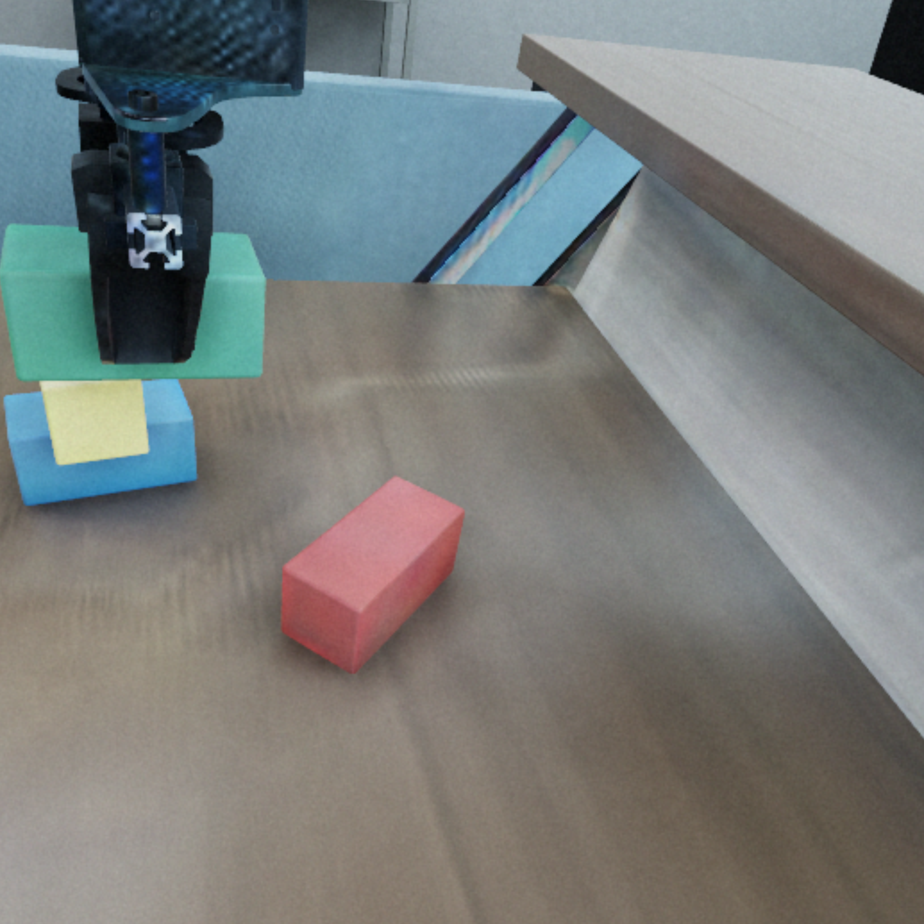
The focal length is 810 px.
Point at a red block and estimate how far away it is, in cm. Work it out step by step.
Pixel: (376, 546)
Edge pixels: (298, 642), (437, 496)
Size in pixels = √((437 - 298)² + (642 - 496)²) = 202 px
True size ≈ 6.7 cm
Depth = focal length · true size / size in pixels = 810 · 6.7 / 202 = 26.9 cm
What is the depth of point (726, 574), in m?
0.310
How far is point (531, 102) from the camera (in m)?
0.621
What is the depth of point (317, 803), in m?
0.216
